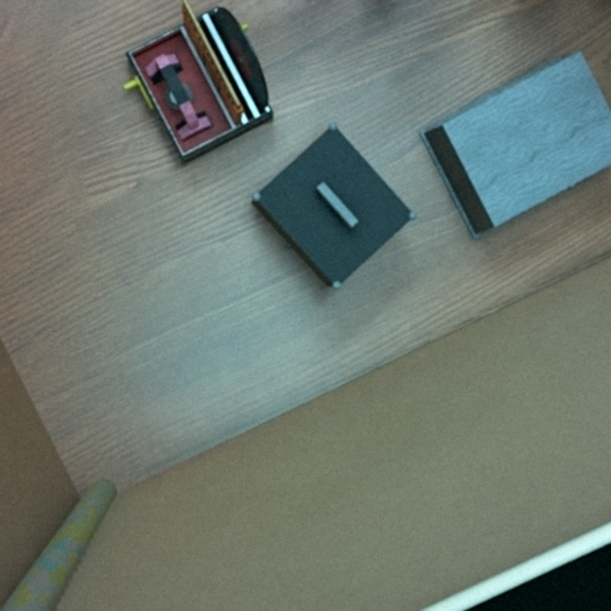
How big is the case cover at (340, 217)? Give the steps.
Real size ≈ 15.9 cm
Opposite edges: (290, 163), (373, 253)
Apparent size = √((373 − 290)² + (253 − 163)²) = 122 px
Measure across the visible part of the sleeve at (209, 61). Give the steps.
Real size ≈ 15.8 cm
Opposite edges: (181, 7), (241, 122)
Apparent size = √((241 − 181)² + (122 − 7)²) = 130 px
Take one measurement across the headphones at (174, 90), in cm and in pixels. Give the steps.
Real size ≈ 11.4 cm
Opposite edges: (157, 57), (197, 134)
Apparent size = √((197 − 157)² + (134 − 57)²) = 87 px
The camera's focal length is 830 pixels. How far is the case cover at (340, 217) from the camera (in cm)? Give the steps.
Distance from the camera = focal length × real size / apparent size = 830 × 15.9 / 122 = 108.2 cm
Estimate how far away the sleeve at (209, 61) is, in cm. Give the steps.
Distance from the camera = focal length × real size / apparent size = 830 × 15.8 / 130 = 100.9 cm
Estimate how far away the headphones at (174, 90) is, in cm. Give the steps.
Distance from the camera = focal length × real size / apparent size = 830 × 11.4 / 87 = 108.8 cm
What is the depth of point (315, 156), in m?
1.075
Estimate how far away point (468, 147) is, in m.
1.112
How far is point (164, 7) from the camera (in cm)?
115.6
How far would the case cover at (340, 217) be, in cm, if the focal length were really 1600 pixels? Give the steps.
Distance from the camera = focal length × real size / apparent size = 1600 × 15.9 / 122 = 208.5 cm
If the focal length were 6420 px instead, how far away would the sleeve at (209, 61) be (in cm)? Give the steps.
Distance from the camera = focal length × real size / apparent size = 6420 × 15.8 / 130 = 780.3 cm
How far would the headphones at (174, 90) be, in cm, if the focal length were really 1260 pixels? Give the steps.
Distance from the camera = focal length × real size / apparent size = 1260 × 11.4 / 87 = 165.1 cm
